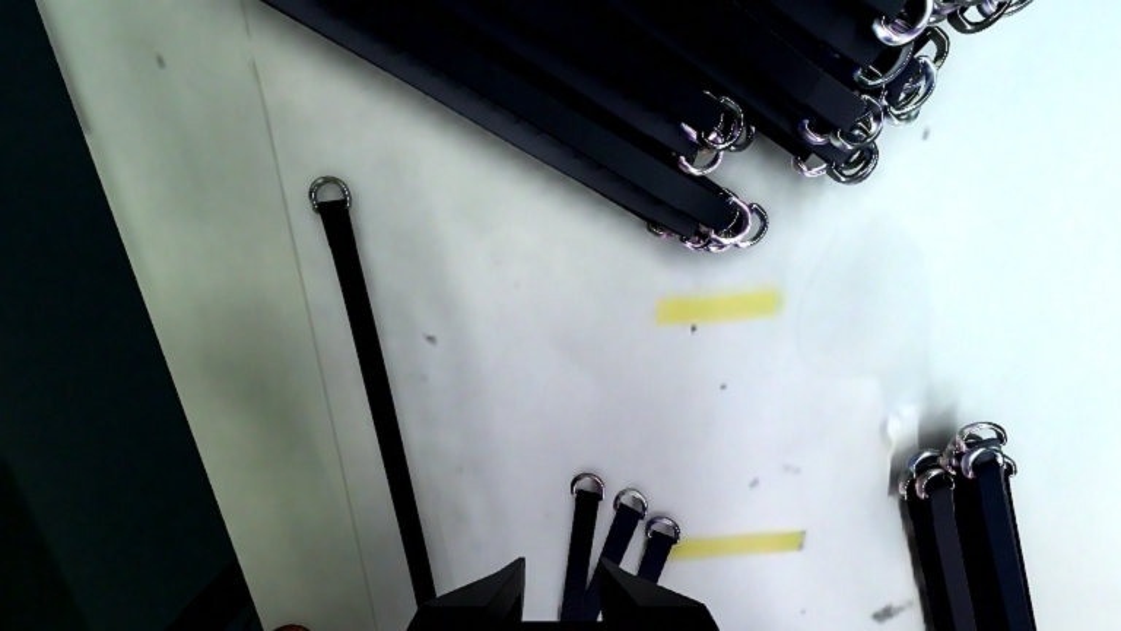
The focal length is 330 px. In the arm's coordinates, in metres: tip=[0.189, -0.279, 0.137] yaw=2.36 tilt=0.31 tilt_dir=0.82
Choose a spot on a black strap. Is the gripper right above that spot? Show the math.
Black strap: pixel (569, 592)
Where the gripper would land: (559, 458)
Error right in the picture ~ 0.007 m
Error up in the picture ~ -0.112 m
Picture right, in the arm's axes = (cos(yaw), sin(yaw)) = (cos(2.36), sin(2.36)) = (-0.710, 0.704)
Picture up, in the arm's axes = (-sin(yaw), cos(yaw)) = (-0.704, -0.710)
Move = error right * picture right + error up * picture up = 0.007 * (-0.710, 0.704) + (-0.112) * (-0.704, -0.710) = (0.074, 0.084) m
New position = tip + move = (0.189, -0.279) + (0.074, 0.084) = (0.263, -0.195) m
Length of the move = sqrt(0.074**2 + 0.084**2) = 0.112 m
Lined up (within 0.02 m)? 0.112 >= 0.02, so no
